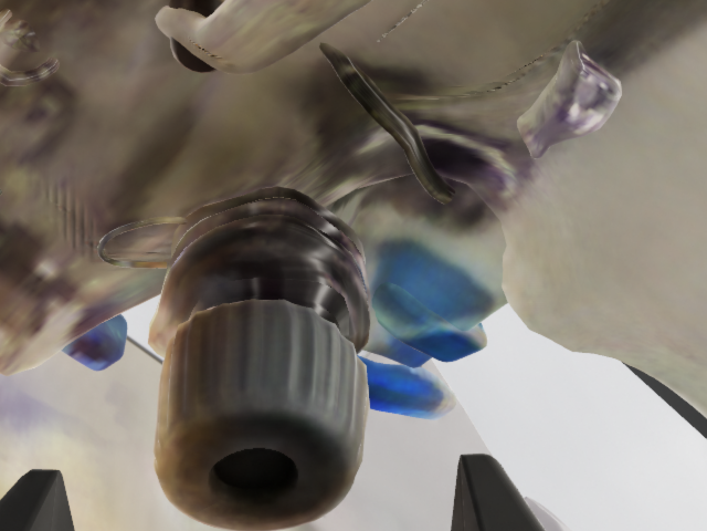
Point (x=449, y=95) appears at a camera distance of 124 mm.
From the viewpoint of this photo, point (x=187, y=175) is 128 mm away.
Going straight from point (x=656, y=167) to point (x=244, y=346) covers 51 mm.
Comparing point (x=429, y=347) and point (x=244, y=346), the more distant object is point (x=429, y=347).
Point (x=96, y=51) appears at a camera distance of 122 mm.
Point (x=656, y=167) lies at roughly 125 mm from the camera.
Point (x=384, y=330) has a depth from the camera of 143 mm.
